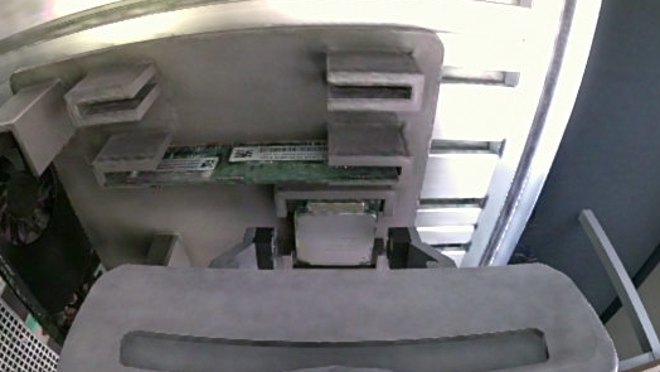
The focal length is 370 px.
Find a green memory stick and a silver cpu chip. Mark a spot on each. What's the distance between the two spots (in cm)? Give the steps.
Green memory stick: at (282, 165), depth ≈ 15.8 cm
Silver cpu chip: at (344, 228), depth ≈ 19.1 cm
Offset in the image plane ≈ 4.0 cm
Depth offset = 19.1 - 15.8 = 3.3 cm
Straight-line distance = sqrt(offset in the image plane^2 + depth offset^2) = sqrt(4.0^2 + 3.3^2) = 5.2 cm
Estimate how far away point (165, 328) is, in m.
0.113
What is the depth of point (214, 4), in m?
0.135
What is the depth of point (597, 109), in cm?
102.7
